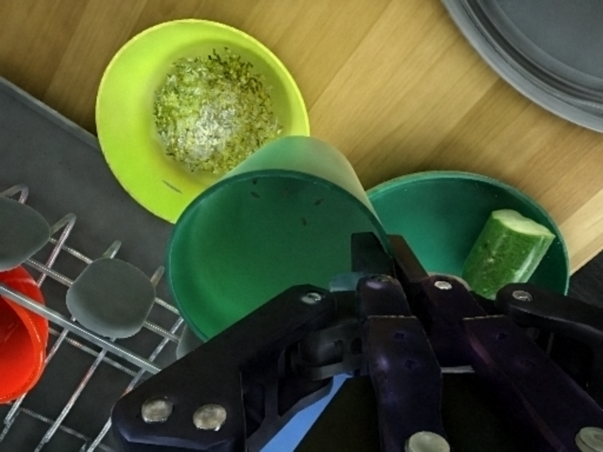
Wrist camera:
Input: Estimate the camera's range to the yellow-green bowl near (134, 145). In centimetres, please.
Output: 29.0 cm.
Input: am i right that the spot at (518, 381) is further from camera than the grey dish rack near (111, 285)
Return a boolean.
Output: False
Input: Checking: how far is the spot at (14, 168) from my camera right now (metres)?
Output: That's 0.304 m.
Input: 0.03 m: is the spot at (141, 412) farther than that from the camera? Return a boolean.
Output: True
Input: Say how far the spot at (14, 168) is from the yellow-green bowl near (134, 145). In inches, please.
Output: 3.3 in
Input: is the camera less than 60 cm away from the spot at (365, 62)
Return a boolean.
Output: True
